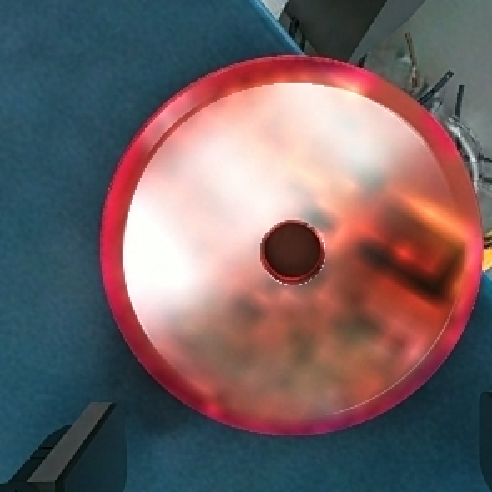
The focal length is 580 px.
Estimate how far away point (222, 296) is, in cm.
14.6
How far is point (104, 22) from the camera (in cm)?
14.8
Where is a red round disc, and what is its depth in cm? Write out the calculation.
Position in the image: (354, 284)
Endpoints: (100, 245), (483, 245)
Size in the image = 483 - 100 = 383 px
Actual size: about 9.7 cm
Depth = focal length * actual size / size in the image = 580 * 9.7 / 383 = 14.7 cm
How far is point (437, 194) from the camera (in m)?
0.144
